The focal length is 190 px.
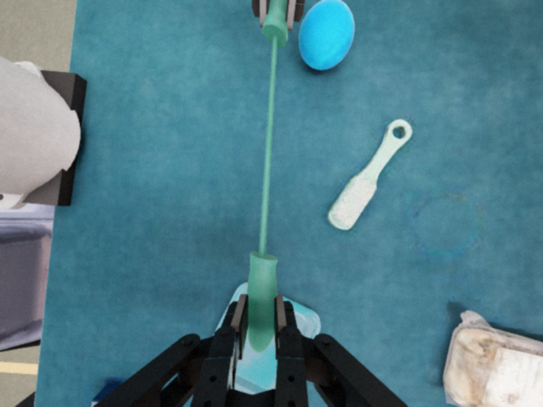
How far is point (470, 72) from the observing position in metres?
0.257

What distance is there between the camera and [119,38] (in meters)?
0.260

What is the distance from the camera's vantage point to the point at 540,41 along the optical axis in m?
0.259

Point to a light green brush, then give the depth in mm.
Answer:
(347,209), 229 mm

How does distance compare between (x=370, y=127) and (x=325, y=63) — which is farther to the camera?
(x=370, y=127)

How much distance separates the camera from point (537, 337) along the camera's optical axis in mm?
243

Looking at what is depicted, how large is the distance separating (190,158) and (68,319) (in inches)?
10.26

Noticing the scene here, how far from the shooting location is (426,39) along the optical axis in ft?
0.851

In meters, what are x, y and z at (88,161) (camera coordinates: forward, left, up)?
(0.253, 0.244, 0.056)

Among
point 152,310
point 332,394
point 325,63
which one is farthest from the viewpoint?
point 152,310

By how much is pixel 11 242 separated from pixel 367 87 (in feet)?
2.100

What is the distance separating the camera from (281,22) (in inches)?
5.98

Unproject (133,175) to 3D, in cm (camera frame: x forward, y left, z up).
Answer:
(25.2, 18.3, 3.7)

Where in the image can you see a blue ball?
[320, 45]

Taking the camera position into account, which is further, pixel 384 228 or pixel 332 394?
pixel 384 228

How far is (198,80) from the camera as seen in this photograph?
25.8cm

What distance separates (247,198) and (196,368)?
17.9 centimetres

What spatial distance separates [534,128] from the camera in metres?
0.254

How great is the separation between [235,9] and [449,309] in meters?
0.490
